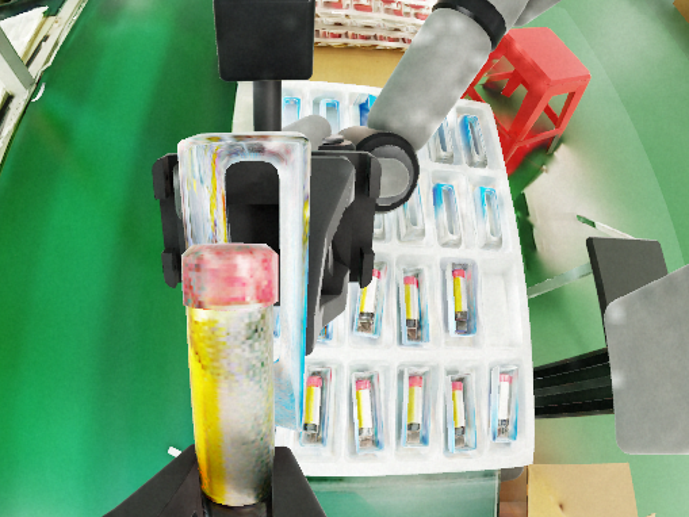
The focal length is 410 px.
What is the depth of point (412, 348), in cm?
40.2
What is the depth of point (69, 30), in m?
0.681
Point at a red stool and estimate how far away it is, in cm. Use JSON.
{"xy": [548, 68], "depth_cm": 103.0}
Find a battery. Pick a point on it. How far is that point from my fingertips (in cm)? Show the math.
Where the fingertips would meet: pixel (241, 465), depth ≈ 8.3 cm
Battery: pixel (229, 403), depth ≈ 6.6 cm
Forward = object depth - fingertip depth = 6.6 - 8.3 = -1.7 cm
Right of the fingertips ≈ 0.0 cm
Down from the fingertips ≈ -2.0 cm
Total distance = √(forward² + right² + down²) = √((-1.7)² + 0.0² + (-2.0)²) = 2.6 cm
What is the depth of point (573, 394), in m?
0.541
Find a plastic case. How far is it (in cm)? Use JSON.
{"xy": [203, 222], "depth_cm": 9.7}
